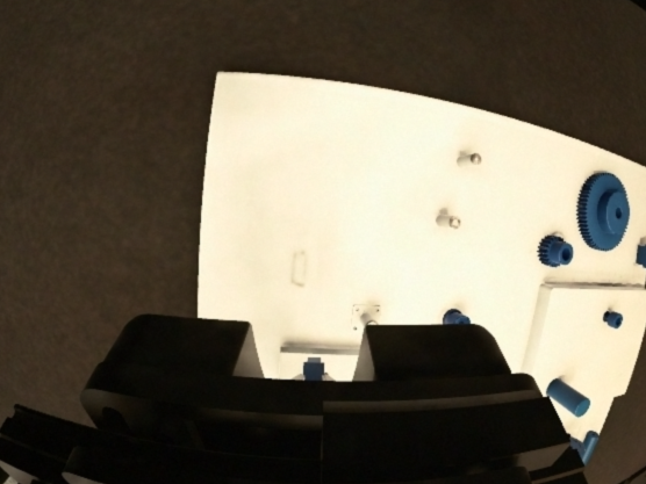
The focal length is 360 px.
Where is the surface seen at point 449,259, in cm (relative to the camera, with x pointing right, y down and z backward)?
(7.9, 1.1, -21.7)

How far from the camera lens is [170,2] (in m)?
0.18

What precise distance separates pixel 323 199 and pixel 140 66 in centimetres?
14.4

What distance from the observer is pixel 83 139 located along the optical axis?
18.8 cm

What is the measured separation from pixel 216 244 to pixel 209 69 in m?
0.11

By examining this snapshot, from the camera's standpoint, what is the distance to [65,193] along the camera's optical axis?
0.19m

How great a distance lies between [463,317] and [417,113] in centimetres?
12.8

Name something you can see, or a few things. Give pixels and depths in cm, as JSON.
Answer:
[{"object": "small blue gear", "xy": [561, 252], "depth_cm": 20.5}, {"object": "blue cylindrical peg", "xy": [573, 397], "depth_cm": 19.9}, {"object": "large blue gear", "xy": [597, 225], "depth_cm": 21.9}]

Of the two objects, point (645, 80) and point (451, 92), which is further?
point (645, 80)

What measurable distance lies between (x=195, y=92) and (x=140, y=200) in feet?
0.24

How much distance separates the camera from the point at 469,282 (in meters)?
0.22

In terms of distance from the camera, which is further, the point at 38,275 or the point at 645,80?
the point at 645,80

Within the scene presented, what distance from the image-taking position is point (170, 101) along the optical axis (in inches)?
7.61

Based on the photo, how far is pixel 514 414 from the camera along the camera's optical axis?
0.115 feet

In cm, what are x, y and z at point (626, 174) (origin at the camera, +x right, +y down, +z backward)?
(26.2, -6.0, -23.1)

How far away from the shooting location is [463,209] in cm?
21.5

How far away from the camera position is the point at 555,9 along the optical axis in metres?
0.21

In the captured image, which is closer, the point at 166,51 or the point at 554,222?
the point at 166,51
